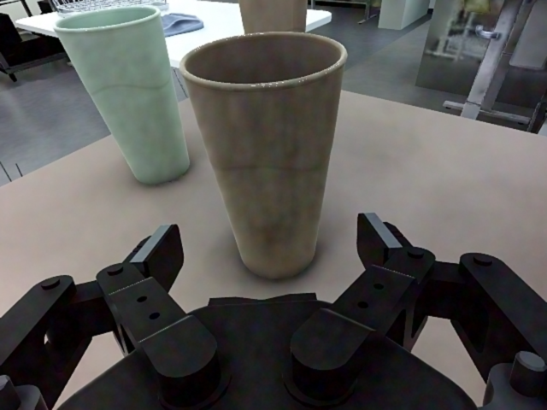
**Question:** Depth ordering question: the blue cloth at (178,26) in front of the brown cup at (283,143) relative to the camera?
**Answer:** No

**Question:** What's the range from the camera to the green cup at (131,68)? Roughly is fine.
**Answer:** 26 centimeters

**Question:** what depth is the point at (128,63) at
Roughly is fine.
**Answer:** 26 centimeters

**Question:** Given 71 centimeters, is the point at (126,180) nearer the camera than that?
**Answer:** Yes

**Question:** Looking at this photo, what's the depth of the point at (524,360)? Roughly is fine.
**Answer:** 6 centimeters

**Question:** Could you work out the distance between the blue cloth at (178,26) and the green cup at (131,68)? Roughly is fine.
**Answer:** 79 centimeters

